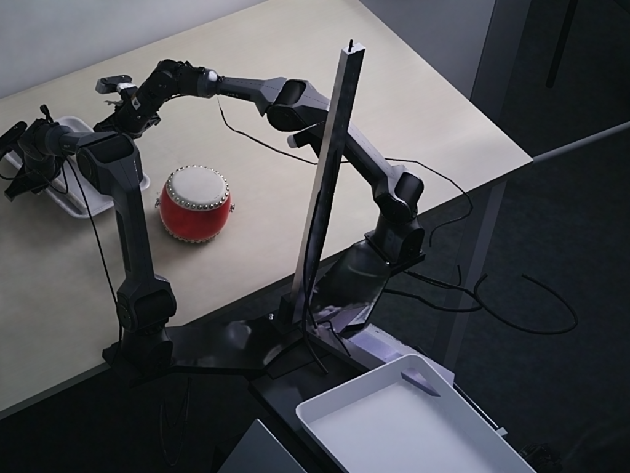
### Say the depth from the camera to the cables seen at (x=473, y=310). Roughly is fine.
4.5 meters.

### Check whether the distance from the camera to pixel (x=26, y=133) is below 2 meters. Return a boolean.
False

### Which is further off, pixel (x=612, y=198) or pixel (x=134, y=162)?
Pixel (x=612, y=198).

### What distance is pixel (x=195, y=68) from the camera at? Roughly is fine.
4.4 meters.

